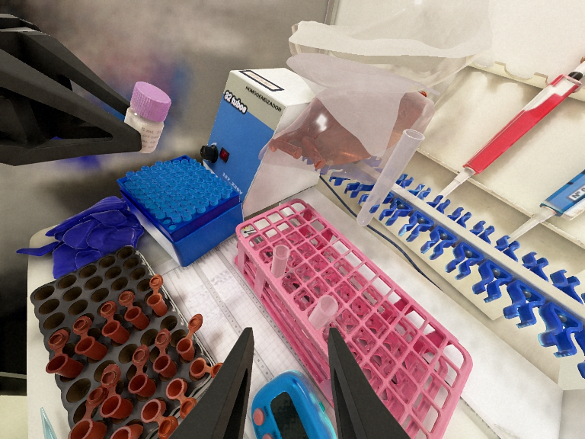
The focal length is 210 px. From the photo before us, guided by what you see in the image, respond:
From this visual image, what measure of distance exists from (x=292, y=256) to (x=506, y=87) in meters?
0.354

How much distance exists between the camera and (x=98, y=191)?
34.5 centimetres

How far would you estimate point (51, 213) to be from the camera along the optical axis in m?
0.323

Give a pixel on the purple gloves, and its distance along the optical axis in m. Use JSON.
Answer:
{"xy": [73, 233], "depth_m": 0.242}

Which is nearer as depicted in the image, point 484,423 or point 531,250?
point 484,423

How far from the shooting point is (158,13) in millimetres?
259

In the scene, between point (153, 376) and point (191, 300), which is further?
point (191, 300)

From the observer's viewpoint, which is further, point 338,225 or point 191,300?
point 338,225

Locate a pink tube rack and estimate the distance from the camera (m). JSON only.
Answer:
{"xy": [284, 301], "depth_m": 0.197}

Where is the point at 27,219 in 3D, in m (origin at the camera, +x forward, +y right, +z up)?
(0.309, -0.396, 0.001)

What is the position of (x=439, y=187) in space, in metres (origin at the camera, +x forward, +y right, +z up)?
(0.315, 0.224, 0.048)

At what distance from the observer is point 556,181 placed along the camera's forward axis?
0.785ft

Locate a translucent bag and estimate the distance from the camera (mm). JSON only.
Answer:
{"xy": [377, 81], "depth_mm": 191}

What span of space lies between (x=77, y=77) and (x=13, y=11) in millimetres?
171

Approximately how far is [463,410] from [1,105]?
17.39 inches

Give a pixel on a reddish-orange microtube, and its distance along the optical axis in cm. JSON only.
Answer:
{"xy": [199, 365], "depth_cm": 18.8}

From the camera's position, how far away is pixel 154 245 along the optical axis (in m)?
0.287

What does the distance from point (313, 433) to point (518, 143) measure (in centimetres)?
38.2

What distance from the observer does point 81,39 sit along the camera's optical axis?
23.5 centimetres

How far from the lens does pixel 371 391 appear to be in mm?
64

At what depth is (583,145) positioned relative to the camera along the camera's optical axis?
8.88 inches
